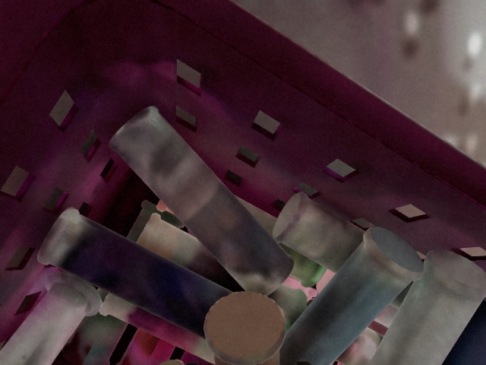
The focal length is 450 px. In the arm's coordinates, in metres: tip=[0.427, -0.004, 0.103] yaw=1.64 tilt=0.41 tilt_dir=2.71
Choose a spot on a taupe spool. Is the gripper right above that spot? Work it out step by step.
Taupe spool: pixel (153, 139)
Where the gripper would land: (237, 364)
Offset right in the picture ~ -0.022 m
Offset up in the picture ~ 0.061 m
Picture right, in the arm's axes = (cos(yaw), sin(yaw)) = (cos(1.64), sin(1.64)) = (-0.069, 0.998)
Picture up, in the arm's axes = (-sin(yaw), cos(yaw)) = (-0.998, -0.069)
Move = offset right * picture right + offset up * picture up = -0.022 * (-0.069, 0.998) + 0.061 * (-0.998, -0.069) = (-0.059, -0.026) m
Goal = tip + move = (0.427, -0.004) + (-0.059, -0.026) = (0.368, -0.030) m
Distance to move = sqrt((-0.059)**2 + (-0.026)**2) = 0.064 m
Lined up (within 0.02 m)? 0.064 >= 0.02, so no
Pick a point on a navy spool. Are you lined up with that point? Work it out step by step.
Navy spool: pixel (94, 249)
Where the gripper would land: (237, 364)
Offset right in the picture ~ -0.037 m
Offset up in the picture ~ 0.034 m
Picture right, in the arm's axes = (cos(yaw), sin(yaw)) = (cos(1.64), sin(1.64)) = (-0.069, 0.998)
Picture up, in the arm's axes = (-sin(yaw), cos(yaw)) = (-0.998, -0.069)
Move = offset right * picture right + offset up * picture up = -0.037 * (-0.069, 0.998) + 0.034 * (-0.998, -0.069) = (-0.031, -0.039) m
Goal = tip + move = (0.427, -0.004) + (-0.031, -0.039) = (0.396, -0.043) m
Distance to move = sqrt((-0.031)**2 + (-0.039)**2) = 0.050 m
Lined up (within 0.02 m)? 0.050 >= 0.02, so no
